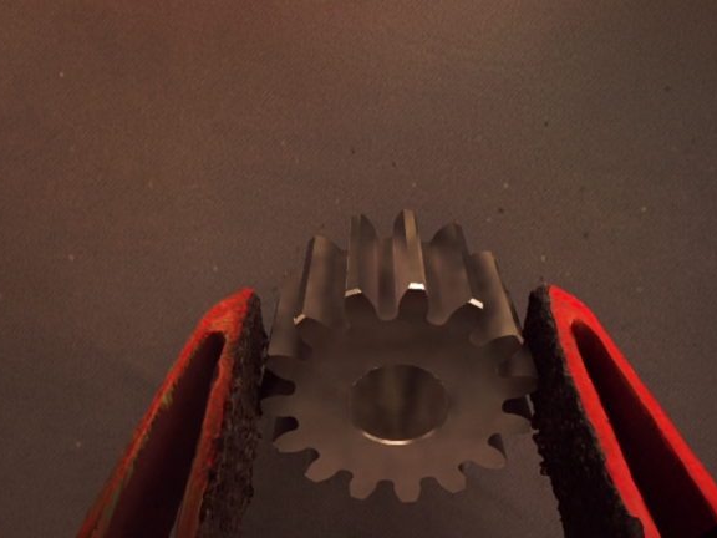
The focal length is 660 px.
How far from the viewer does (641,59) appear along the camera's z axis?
202 millimetres

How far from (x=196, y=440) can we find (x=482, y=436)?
0.044 meters

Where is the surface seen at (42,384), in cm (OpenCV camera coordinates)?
(-9.7, 3.5, 20.3)

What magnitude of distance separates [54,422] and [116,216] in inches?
2.61

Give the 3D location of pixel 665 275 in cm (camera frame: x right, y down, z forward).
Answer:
(9.4, 0.2, 20.0)

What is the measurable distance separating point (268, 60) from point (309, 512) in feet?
0.458

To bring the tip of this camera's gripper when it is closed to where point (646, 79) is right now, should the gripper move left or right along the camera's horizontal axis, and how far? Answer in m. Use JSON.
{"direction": "right", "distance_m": 0.083}

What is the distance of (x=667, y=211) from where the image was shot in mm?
200

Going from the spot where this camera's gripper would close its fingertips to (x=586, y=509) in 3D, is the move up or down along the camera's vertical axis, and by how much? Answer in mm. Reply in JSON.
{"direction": "down", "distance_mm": 19}

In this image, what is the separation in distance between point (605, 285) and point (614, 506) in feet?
0.445

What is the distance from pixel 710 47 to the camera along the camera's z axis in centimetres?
20.1

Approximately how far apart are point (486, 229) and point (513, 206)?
0.011 m

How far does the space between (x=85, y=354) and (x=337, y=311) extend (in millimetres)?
135

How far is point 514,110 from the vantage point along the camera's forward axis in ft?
0.664

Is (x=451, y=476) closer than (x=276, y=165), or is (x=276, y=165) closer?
(x=451, y=476)

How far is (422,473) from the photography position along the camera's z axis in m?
0.106

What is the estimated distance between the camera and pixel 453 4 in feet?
0.668

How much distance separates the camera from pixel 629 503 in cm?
7.5

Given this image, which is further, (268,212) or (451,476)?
(268,212)

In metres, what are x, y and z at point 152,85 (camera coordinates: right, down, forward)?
(-0.064, -0.057, 0.205)

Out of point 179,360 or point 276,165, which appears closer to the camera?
point 179,360

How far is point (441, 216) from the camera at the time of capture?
0.663ft

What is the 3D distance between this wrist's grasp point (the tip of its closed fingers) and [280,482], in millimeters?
106

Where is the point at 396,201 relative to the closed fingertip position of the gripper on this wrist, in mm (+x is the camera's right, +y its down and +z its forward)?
(6, -32, 87)

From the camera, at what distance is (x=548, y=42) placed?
20.3 centimetres
